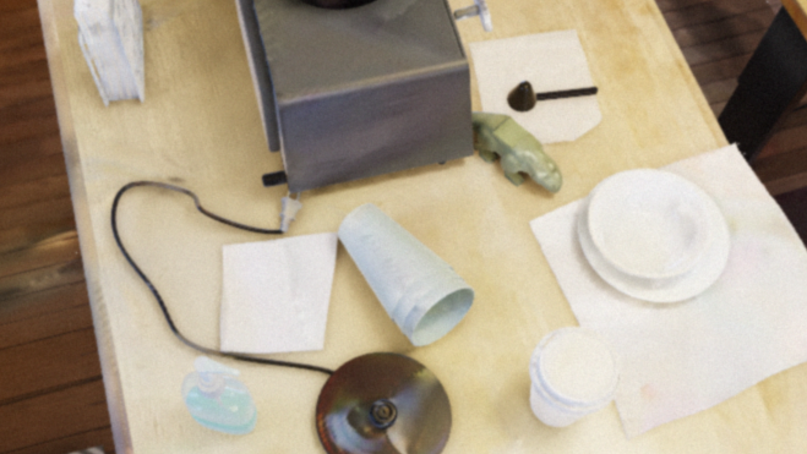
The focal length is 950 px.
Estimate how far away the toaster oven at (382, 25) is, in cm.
100.8
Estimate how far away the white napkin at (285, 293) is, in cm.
109.1
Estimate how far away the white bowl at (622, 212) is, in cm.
104.9
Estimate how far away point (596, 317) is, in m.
1.077
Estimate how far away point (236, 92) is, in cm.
122.1
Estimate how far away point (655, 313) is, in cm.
107.7
